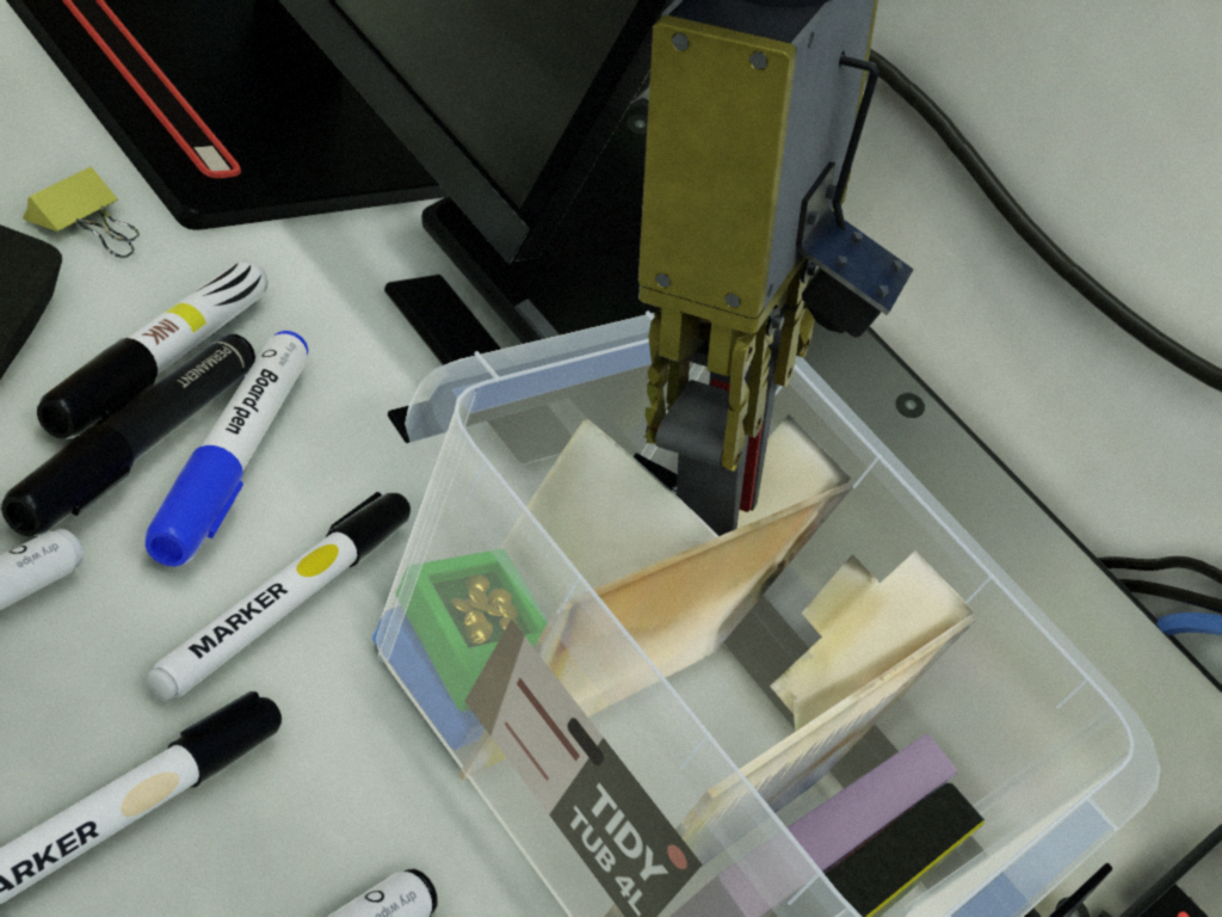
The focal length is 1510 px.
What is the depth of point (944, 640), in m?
0.529
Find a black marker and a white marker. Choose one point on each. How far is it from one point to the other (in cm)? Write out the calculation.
Black marker: at (233, 354), depth ≈ 59.8 cm
White marker: at (281, 364), depth ≈ 60.5 cm
Gap in the image plane ≈ 1.8 cm
Depth gap = 60.5 - 59.8 = 0.7 cm
Distance = √(gap in the image plane² + depth gap²) = √(1.8² + 0.7²) = 1.9 cm
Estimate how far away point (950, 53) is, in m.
0.649
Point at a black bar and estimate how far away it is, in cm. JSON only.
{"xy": [420, 302], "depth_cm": 69.2}
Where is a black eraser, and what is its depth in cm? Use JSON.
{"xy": [899, 866], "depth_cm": 50.7}
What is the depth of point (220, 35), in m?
0.766
